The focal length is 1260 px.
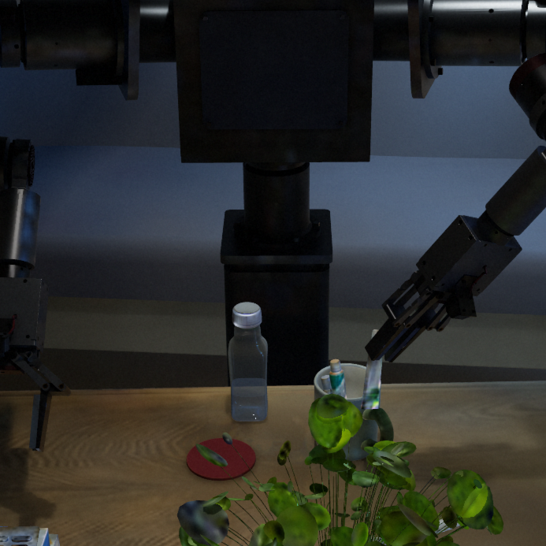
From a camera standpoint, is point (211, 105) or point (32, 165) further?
point (211, 105)

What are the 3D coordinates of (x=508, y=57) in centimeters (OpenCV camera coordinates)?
(32.3, -29.6, 173.7)

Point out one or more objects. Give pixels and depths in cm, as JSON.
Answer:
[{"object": "green potted plant", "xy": [409, 525], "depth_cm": 110.1}, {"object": "tube", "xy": [372, 391], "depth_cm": 151.5}, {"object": "clear plastic water bottle", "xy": [242, 378], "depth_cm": 168.0}]

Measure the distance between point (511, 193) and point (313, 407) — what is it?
1.091 ft

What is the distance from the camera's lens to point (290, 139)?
1.809 m

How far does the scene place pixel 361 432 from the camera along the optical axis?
1612 millimetres

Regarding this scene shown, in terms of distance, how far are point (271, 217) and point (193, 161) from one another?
15.5 cm

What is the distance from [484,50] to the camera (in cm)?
173.8

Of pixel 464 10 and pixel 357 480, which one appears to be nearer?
pixel 357 480

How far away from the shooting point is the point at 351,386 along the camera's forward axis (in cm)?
167.2

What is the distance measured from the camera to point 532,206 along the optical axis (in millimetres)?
1350

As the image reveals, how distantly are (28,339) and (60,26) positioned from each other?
0.507 m

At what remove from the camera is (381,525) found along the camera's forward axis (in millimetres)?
1115

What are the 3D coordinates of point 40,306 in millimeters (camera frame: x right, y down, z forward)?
(-267, 39, 1455)

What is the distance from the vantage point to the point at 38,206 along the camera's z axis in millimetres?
1503

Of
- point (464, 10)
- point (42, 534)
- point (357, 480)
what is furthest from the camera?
point (464, 10)

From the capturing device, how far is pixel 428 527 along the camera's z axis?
1.057 m

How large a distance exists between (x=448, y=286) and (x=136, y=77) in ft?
1.938
